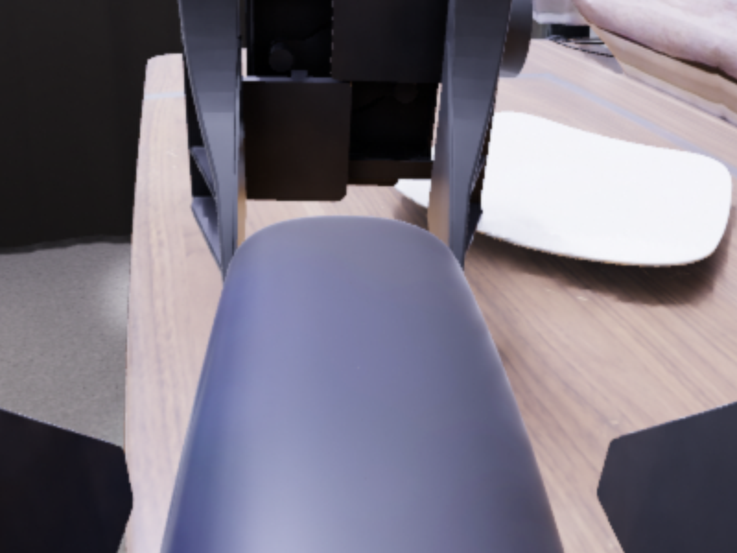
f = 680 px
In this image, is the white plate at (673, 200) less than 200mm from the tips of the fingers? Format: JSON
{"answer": false}
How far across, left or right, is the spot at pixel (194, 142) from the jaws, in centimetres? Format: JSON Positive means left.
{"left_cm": 5.6}
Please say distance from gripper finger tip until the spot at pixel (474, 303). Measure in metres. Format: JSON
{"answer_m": 0.074}
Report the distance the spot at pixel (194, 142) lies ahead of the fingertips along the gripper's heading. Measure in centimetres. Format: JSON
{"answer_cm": 16.7}
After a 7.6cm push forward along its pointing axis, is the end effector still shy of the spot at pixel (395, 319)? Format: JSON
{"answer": false}
